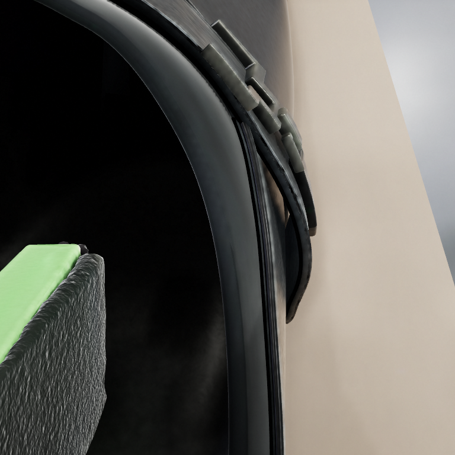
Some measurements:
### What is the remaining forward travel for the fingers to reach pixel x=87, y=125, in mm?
80 millimetres

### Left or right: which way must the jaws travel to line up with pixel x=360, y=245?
right

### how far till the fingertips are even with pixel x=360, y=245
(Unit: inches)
3.6 inches

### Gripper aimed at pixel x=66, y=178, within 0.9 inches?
nope

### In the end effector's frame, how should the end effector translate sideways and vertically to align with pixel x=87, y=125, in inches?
1.7 inches left, 0.5 inches up

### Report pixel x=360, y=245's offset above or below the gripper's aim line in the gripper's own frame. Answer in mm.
23 millimetres down

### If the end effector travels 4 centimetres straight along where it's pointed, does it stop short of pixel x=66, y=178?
yep

